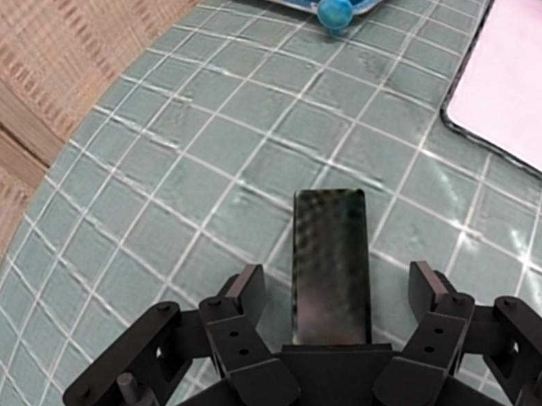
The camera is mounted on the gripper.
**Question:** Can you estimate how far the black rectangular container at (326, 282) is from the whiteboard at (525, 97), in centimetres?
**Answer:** Best guess: 22.1 centimetres.

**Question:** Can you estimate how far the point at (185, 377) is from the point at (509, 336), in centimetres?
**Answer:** Best guess: 16.3 centimetres.

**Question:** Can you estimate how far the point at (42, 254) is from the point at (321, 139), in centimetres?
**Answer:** Best guess: 23.3 centimetres.

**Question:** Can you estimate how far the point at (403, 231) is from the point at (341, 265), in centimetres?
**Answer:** Best guess: 5.9 centimetres.

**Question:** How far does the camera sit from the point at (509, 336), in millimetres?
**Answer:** Maybe 82 millimetres.

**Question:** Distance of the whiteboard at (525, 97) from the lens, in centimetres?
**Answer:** Depth: 19.4 centimetres.

